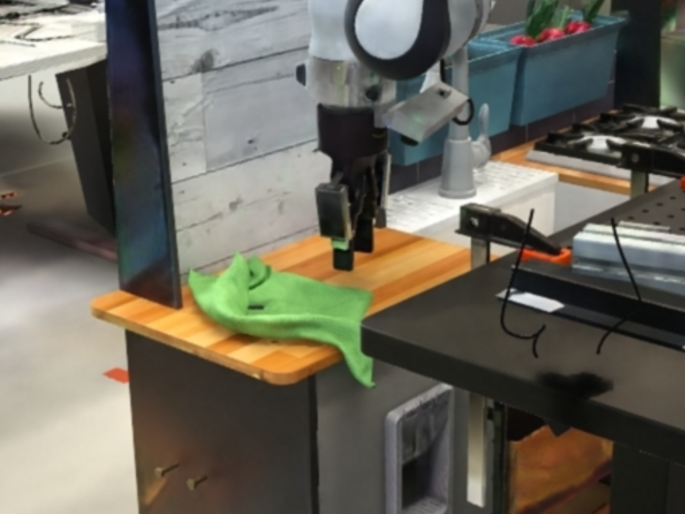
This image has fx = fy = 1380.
In the actual world, the toy radish located at (x=530, y=24) is how far from the green towel located at (x=331, y=312)? (Unit: m)
Answer: 0.7
What's the depth of the green towel located at (x=331, y=312) in this frame? (Unit: m)
Answer: 1.4
the toy radish located at (x=530, y=24) further from lens than point (x=253, y=198)
Answer: Yes
Tell me how far it is between point (x=287, y=74) and point (x=378, y=163). (Unit: m)
Answer: 0.2
distance camera point (x=682, y=168)
(Unit: m)
Answer: 1.3
At what distance from the camera does point (x=197, y=288) appear? (Unit: m)
Answer: 1.5
Guess how far point (x=66, y=463) is from the lens. (Unit: m)
Answer: 2.3
As seen in the photo, which lies farther from the camera: point (x=642, y=366) or point (x=287, y=74)?
Answer: point (x=287, y=74)
